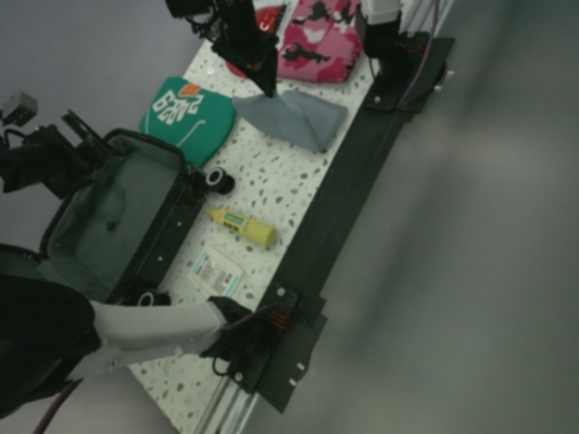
Query: Can you tell me whether the spot at <292, 51> or the spot at <465, 321> is closer to the camera?
Result: The nearer one is the spot at <465, 321>.
Query: What's the range from the camera to the yellow bottle at <233, 224>?
Result: It's about 66.5 cm away.
Query: Depth to the blue grey folded cloth at <317, 122>, please.
Result: Close to 67.4 cm.
Query: I want the one farther from the camera, the spot at <363, 383> or the spot at <242, 296>.
Result: The spot at <242, 296> is further away.
Query: If I'm looking through this camera, how far away is the spot at <55, 142>?
Result: Looks like 50.6 cm.
Query: The yellow bottle at <233, 224> and the blue grey folded cloth at <317, 122>: distance?
Result: 30.5 cm or so.
Query: Estimate the camera's range to the spot at <263, 262>.
Result: Its depth is about 63.0 cm.
